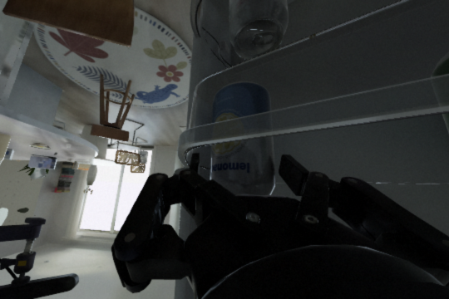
Query: In the picture from the camera on the wrist, what's the up/down difference between the point at [272, 22] and the gripper's direction line? No need to be exact. Tell me briefly.
Result: Should be 5 inches up.
Query: How far must the jaws travel forward to reach the level of the point at [211, 6]? No need to be exact. Tell me briefly.
Result: Approximately 7 inches.
Query: How far do you have to raise or lower the gripper, in its own frame, to point straight at the point at [273, 1]? No need to be exact. Tell me briefly.
Result: About 6 inches up.
Query: How much more forward travel do the fingers need to be level with the point at [273, 1]? No need to be exact. Tell me briefly.
Result: Roughly 2 inches ahead of the tips.
Query: Tell me the sideways distance I'd have to cover to line up with the point at [211, 6]. No need to be exact. Tell me briefly.
Result: 1 inch to the left.
Query: Would you say the point at [273, 1] is left or right of the gripper? Tell me briefly.
Result: Looks like right.
Query: Approach-axis distance from fingertips to the point at [272, 22], please. No need to be exact. Tell me briefly.
Result: 2 inches along the approach axis.
